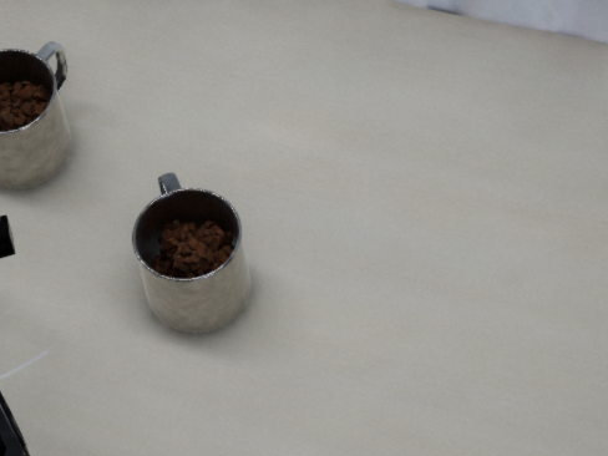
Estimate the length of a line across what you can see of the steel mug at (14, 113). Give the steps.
Physical span ~ 11.0 cm
Endpoints: (4, 48), (27, 186)
Span in pixels = sqrt((27 - 4)**2 + (186 - 48)**2) = 140 px
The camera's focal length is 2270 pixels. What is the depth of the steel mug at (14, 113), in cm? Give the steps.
Distance = focal length * physical span / span in pixels = 2270 * 11.0 / 140 = 178.4 cm
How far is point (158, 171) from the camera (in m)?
1.792
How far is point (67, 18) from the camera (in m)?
1.880
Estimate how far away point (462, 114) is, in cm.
178.9
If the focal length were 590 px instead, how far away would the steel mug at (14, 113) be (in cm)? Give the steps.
Distance = focal length * physical span / span in pixels = 590 * 11.0 / 140 = 46.4 cm
